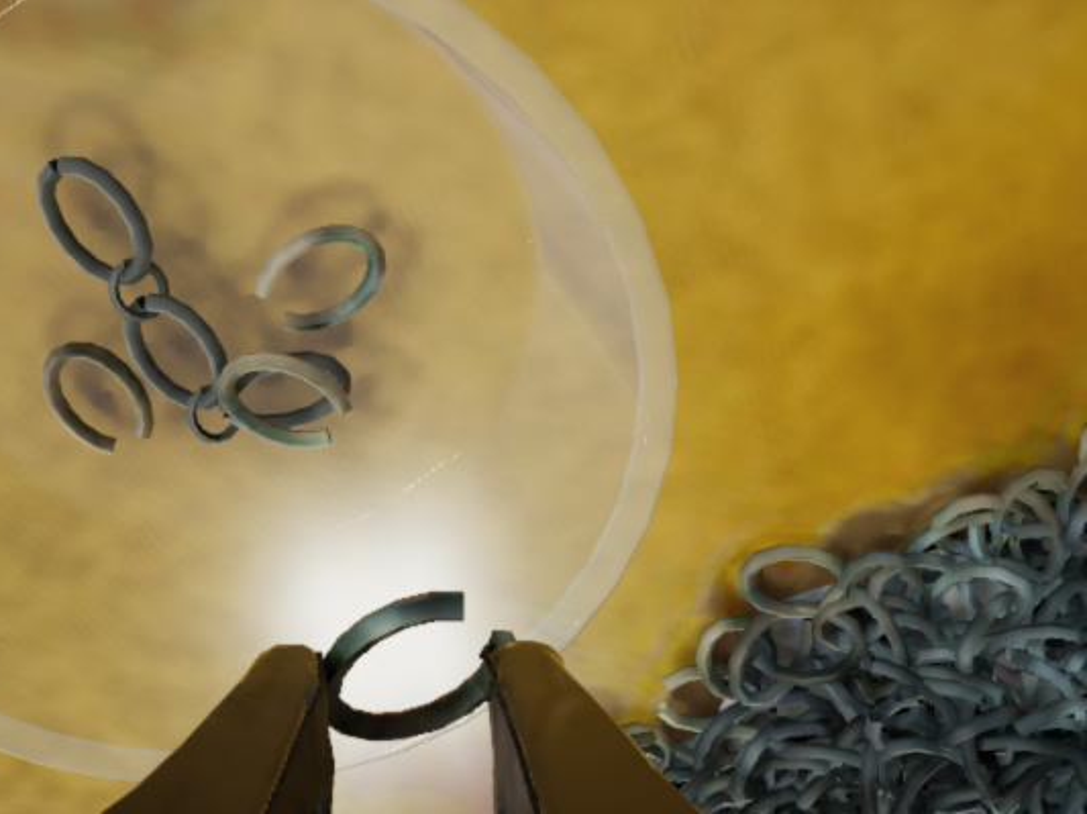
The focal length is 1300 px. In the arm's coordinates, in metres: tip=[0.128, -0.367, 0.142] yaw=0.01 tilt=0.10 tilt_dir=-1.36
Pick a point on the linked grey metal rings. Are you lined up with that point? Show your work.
Linked grey metal rings: at (125, 205)
Going straight down, the gripper lands at: (409, 277)
Offset right in the image ≈ -0.038 m
Offset up in the image ≈ 0.015 m
Image right, in the arm's axes = (cos(yaw), sin(yaw)) = (cos(0.01), sin(0.01)) = (1.000, 0.010)
Image up, in the arm's axes = (-sin(yaw), cos(yaw)) = (-0.010, 1.000)
Move = offset right * image right + offset up * image up = -0.038 * (1.000, 0.010) + 0.015 * (-0.010, 1.000) = (-0.038, 0.015) m
Target = tip + move = (0.128, -0.367) + (-0.038, 0.015) = (0.090, -0.352) m
Distance to move = sqrt((-0.038)^2 + 0.015^2) = 0.041 m
Lined up (within 0.02 m)? 0.041 >= 0.02, so no
